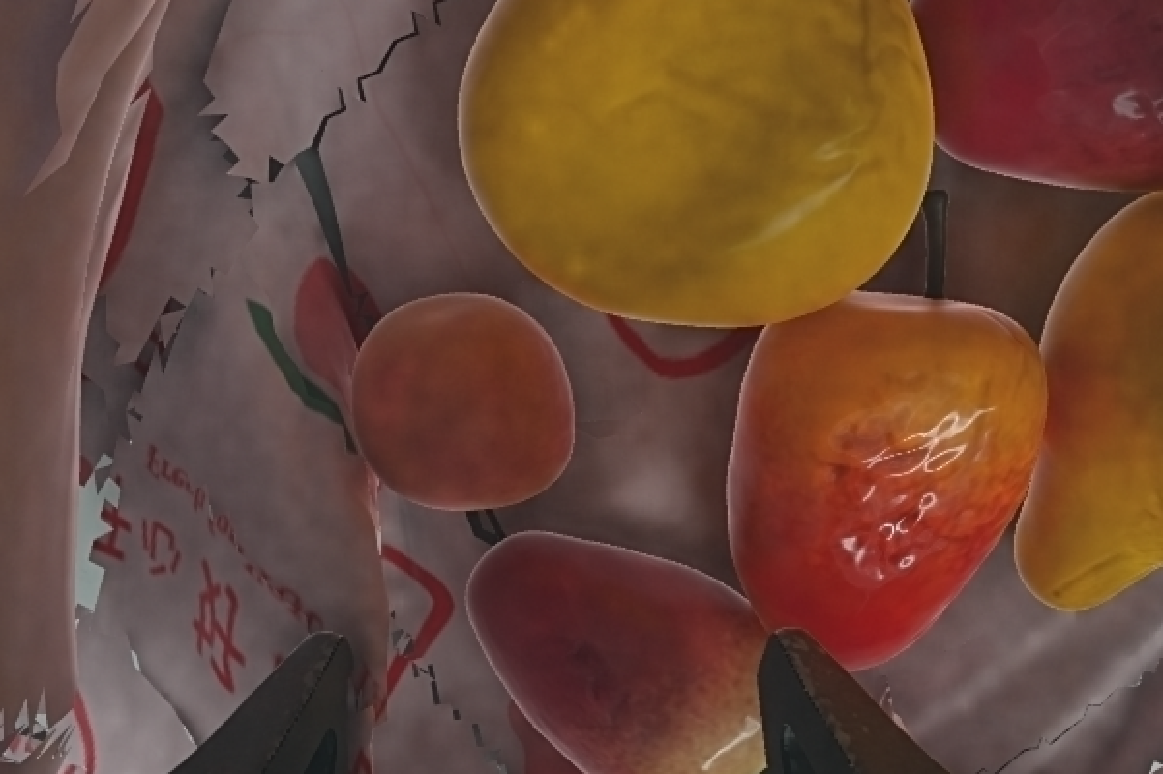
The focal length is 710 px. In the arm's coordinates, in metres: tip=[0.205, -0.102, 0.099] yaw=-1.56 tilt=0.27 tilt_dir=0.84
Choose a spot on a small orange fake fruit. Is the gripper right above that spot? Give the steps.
Small orange fake fruit: at (424, 366)
Spot straight below the gripper: (605, 498)
Gap right in the picture ~ -0.025 m
Gap up in the picture ~ 0.037 m
Picture right, in the arm's axes = (cos(yaw), sin(yaw)) = (cos(-1.56), sin(-1.56)) = (0.011, -1.000)
Picture up, in the arm's axes = (-sin(yaw), cos(yaw)) = (1.000, 0.011)
Move = gap right * picture right + gap up * picture up = -0.025 * (0.011, -1.000) + 0.037 * (1.000, 0.011) = (0.037, 0.025) m
Goal = tip + move = (0.205, -0.102) + (0.037, 0.025) = (0.242, -0.077) m
Distance to move = sqrt(0.037**2 + 0.025**2) = 0.045 m
Lined up (within 0.02 m)? 0.045 >= 0.02, so no
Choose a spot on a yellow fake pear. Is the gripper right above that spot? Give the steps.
Yellow fake pear: at (722, 180)
Spot straight below the gripper: (605, 498)
Gap right in the picture ~ 0.018 m
Gap up in the picture ~ 0.068 m
Picture right, in the arm's axes = (cos(yaw), sin(yaw)) = (cos(-1.56), sin(-1.56)) = (0.011, -1.000)
Picture up, in the arm's axes = (-sin(yaw), cos(yaw)) = (1.000, 0.011)
Move = gap right * picture right + gap up * picture up = 0.018 * (0.011, -1.000) + 0.068 * (1.000, 0.011) = (0.068, -0.017) m
Goal = tip + move = (0.205, -0.102) + (0.068, -0.017) = (0.273, -0.119) m
Distance to move = sqrt(0.068**2 + (-0.017)**2) = 0.070 m
Lined up (within 0.02 m)? 0.070 >= 0.02, so no
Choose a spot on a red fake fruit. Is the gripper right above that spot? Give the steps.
Red fake fruit: at (943, 428)
Spot straight below the gripper: (605, 498)
Gap right in the picture ~ 0.049 m
Gap up in the picture ~ 0.037 m
Picture right, in the arm's axes = (cos(yaw), sin(yaw)) = (cos(-1.56), sin(-1.56)) = (0.011, -1.000)
Picture up, in the arm's axes = (-sin(yaw), cos(yaw)) = (1.000, 0.011)
Move = gap right * picture right + gap up * picture up = 0.049 * (0.011, -1.000) + 0.037 * (1.000, 0.011) = (0.038, -0.049) m
Goal = tip + move = (0.205, -0.102) + (0.038, -0.049) = (0.243, -0.151) m
Distance to move = sqrt(0.038**2 + (-0.049)**2) = 0.062 m
Lined up (within 0.02 m)? 0.062 >= 0.02, so no
